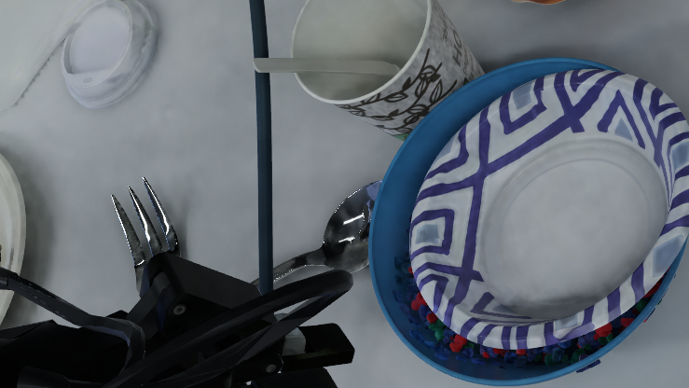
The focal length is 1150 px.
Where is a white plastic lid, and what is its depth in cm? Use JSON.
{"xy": [125, 37], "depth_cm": 87.2}
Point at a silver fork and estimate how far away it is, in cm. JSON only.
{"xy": [129, 233], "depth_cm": 81.6}
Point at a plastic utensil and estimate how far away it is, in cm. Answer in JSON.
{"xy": [378, 67], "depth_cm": 65.4}
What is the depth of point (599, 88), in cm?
56.9
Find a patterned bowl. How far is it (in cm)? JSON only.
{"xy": [536, 232], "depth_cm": 59.6}
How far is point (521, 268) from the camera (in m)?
0.591
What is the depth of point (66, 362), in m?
0.441
